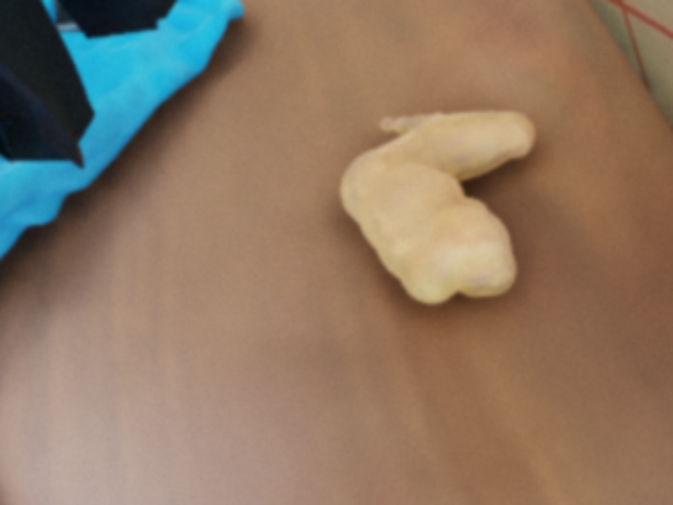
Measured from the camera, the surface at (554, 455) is 15 cm away.
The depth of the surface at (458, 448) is 16 cm.
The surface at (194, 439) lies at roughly 17 cm from the camera.
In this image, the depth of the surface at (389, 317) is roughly 18 cm.
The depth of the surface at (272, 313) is 18 cm.
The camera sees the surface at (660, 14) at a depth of 19 cm.
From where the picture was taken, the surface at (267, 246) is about 20 cm away.
